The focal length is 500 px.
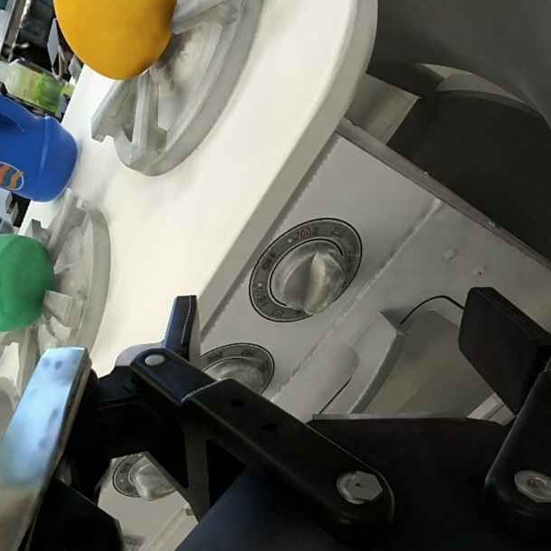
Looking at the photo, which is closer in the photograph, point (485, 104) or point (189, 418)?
point (189, 418)

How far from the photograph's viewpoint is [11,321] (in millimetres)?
279

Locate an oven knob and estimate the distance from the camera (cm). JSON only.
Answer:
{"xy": [313, 290], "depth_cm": 22.7}

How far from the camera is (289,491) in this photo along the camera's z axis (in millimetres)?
73

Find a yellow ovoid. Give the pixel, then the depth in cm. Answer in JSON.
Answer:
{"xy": [130, 22], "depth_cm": 22.8}

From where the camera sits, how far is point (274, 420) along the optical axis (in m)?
0.08

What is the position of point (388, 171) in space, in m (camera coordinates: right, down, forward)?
(0.047, -0.043, 0.226)

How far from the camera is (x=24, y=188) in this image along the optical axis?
0.37m

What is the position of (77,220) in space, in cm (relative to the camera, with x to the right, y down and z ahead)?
(-12.4, -3.4, 30.6)

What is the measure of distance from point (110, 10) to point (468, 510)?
0.23 m

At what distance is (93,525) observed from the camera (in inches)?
2.67

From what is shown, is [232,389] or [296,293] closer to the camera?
[232,389]

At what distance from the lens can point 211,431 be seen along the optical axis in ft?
0.28

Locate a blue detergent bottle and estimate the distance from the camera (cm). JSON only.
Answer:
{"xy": [47, 155], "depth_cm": 35.3}

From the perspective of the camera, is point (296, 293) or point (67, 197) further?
point (67, 197)

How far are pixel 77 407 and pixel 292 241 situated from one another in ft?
0.48

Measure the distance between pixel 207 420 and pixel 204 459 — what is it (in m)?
0.01

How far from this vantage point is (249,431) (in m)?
0.08

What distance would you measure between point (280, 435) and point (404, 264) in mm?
199

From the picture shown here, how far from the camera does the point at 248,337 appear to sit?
0.25 meters
